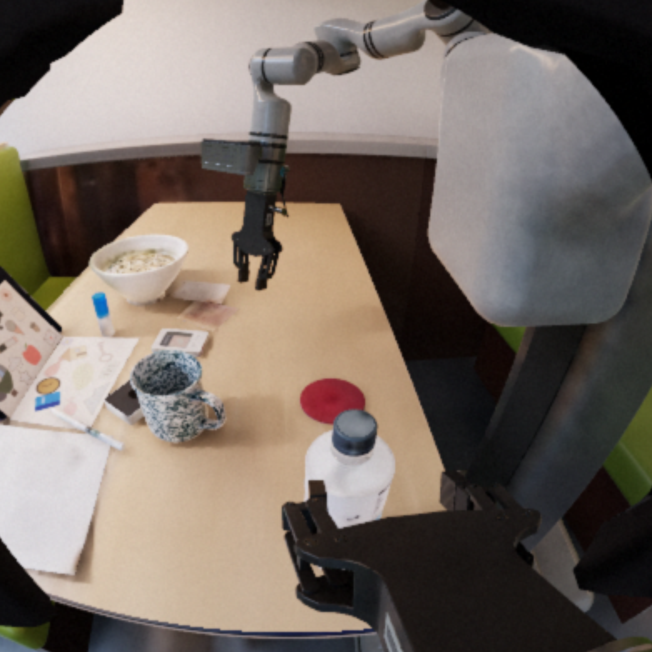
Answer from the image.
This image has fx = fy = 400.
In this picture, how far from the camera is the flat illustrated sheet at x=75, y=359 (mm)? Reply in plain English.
The depth of the flat illustrated sheet at x=75, y=359 is 578 mm.
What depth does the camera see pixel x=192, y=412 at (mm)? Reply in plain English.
Pixel x=192, y=412 appears at a camera distance of 454 mm.
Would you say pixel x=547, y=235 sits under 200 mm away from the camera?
No
